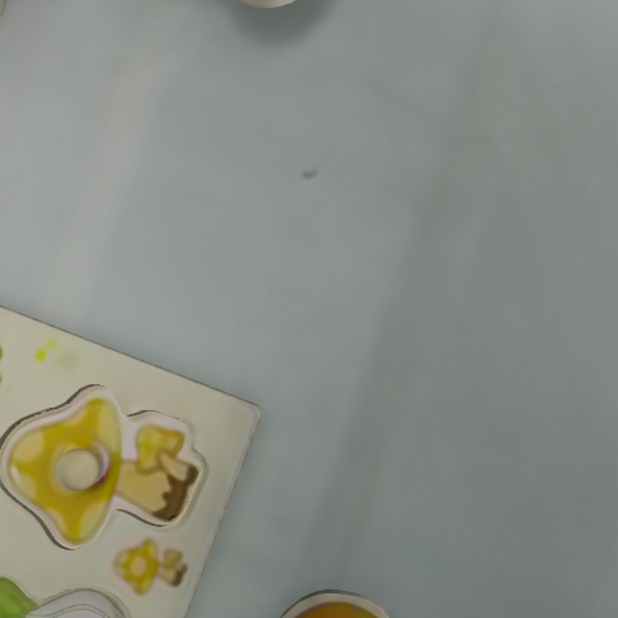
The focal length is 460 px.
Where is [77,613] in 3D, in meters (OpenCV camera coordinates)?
(-0.075, 0.101, 0.146)

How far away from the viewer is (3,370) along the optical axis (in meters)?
0.16

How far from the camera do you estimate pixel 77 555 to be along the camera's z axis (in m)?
0.15

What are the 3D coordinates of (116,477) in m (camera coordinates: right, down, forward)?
(-0.062, 0.057, 0.150)

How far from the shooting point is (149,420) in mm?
152

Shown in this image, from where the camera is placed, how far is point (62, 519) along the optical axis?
5.88 inches

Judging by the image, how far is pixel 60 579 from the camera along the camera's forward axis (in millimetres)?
146

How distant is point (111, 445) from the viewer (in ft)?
0.50

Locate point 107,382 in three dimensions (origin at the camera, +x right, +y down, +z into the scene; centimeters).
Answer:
(-6.5, 2.6, 15.5)

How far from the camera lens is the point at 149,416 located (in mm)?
152

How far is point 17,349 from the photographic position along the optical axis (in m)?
0.16

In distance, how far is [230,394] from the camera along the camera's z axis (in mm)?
154

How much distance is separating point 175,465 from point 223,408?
0.02 m
